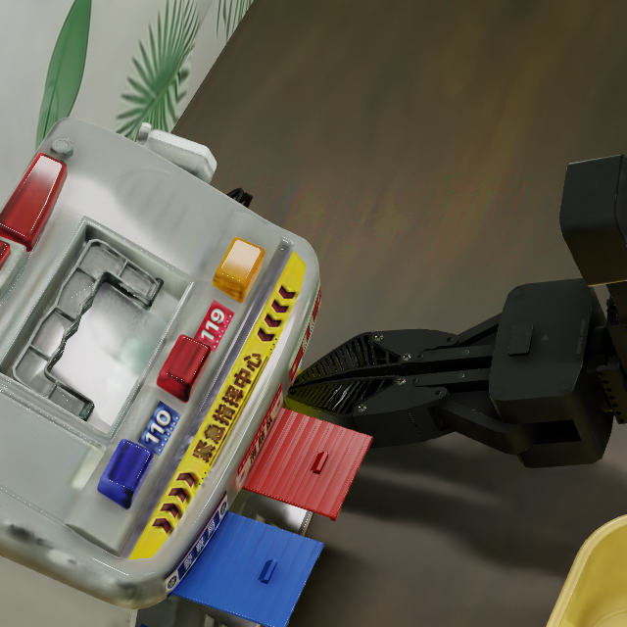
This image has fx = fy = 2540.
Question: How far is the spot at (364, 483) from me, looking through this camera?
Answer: roughly 1.38m

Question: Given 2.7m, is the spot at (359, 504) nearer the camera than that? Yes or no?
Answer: yes

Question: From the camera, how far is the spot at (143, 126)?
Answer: roughly 1.33m

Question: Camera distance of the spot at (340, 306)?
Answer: roughly 1.46m

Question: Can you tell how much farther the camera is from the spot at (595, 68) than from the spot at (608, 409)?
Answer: roughly 0.34m

